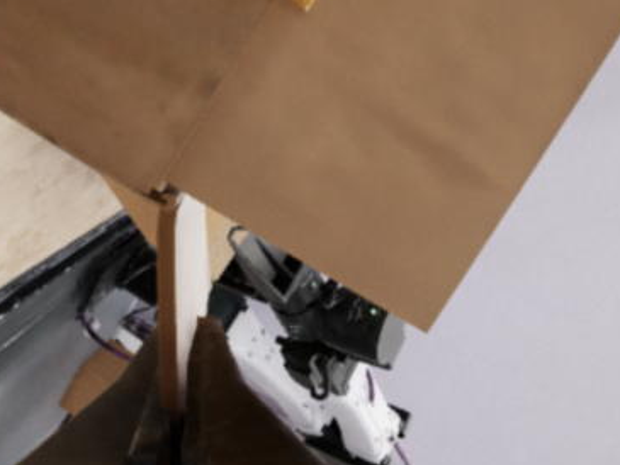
Query: From the camera, how far is the surface at (175, 95)?
[A] 8.3 cm
[B] 3.8 cm
Result: [A] 8.3 cm
Query: Which is closer to where the photo was taken from, the surface at (491, 151) or the surface at (243, 308)?
[A] the surface at (243, 308)
[B] the surface at (491, 151)
Result: [B] the surface at (491, 151)
Query: Depth estimate for the surface at (591, 223), please.
[A] 100.4 cm
[B] 50.8 cm
[C] 36.2 cm
[D] 71.4 cm
Result: [A] 100.4 cm
Query: Distance to the surface at (522, 341) exceeds distance to the surface at (216, 140) by how much?
[A] 99.7 cm
[B] 52.4 cm
Result: [A] 99.7 cm
Query: Let me know the depth of the surface at (520, 403).
[A] 111.8 cm
[B] 167.0 cm
Result: [A] 111.8 cm
